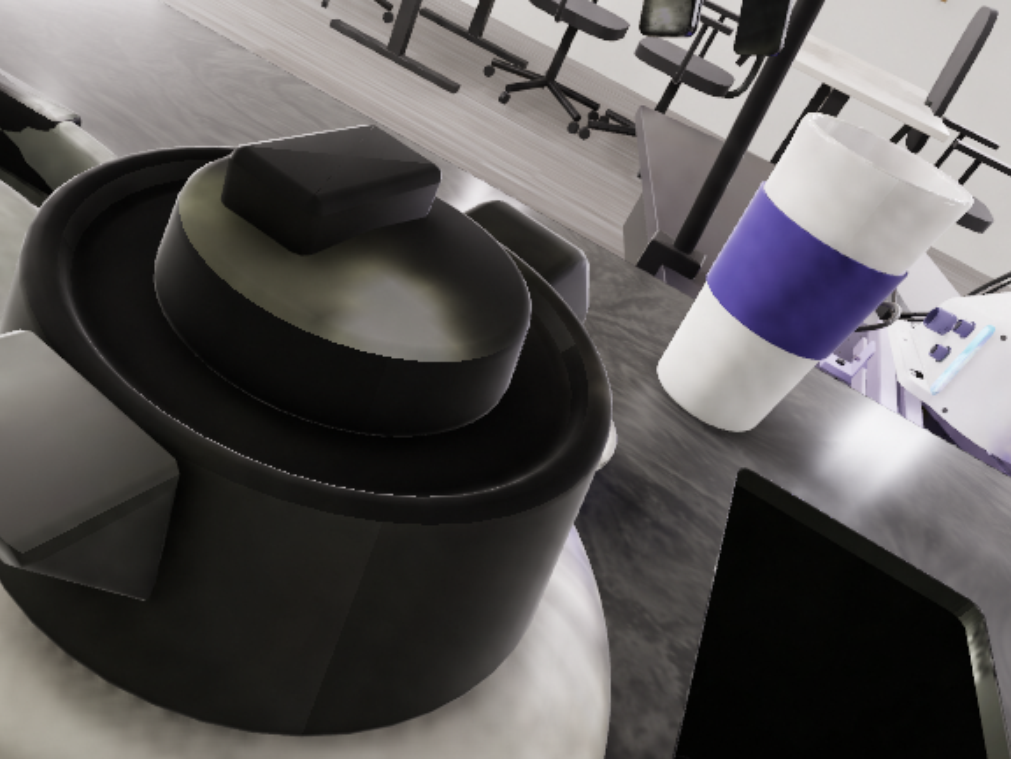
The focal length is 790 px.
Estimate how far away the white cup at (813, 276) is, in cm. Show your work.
Actual size ≈ 17.4 cm
Opposite edges: (718, 426), (897, 146)
Apparent size = √((897 − 718)² + (426 − 146)²) = 332 px
Distance from the camera = focal length × actual size / apparent size = 790 × 17.4 / 332 = 41.4 cm
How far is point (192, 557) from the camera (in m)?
0.089
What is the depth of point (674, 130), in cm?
152.4
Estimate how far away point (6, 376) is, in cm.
8.2
